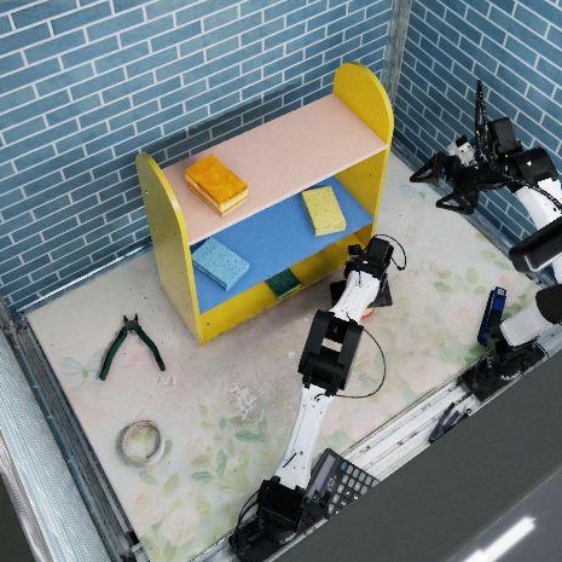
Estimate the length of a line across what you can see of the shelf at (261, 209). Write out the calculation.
Actual span ≈ 56.7 cm
Edges: (155, 256), (389, 153)
Span in pixels = √((389 − 155)² + (256 − 153)²) = 256 px
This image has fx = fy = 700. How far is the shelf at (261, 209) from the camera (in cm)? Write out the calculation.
Distance = focal length × actual span ÷ span in pixels = 700 × 56.7 ÷ 256 = 155.0 cm
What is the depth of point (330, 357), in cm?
127.4
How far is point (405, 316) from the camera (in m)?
1.703
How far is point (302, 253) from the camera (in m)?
1.655
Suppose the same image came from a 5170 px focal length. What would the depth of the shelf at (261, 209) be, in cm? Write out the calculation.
Distance = focal length × actual span ÷ span in pixels = 5170 × 56.7 ÷ 256 = 1145.1 cm
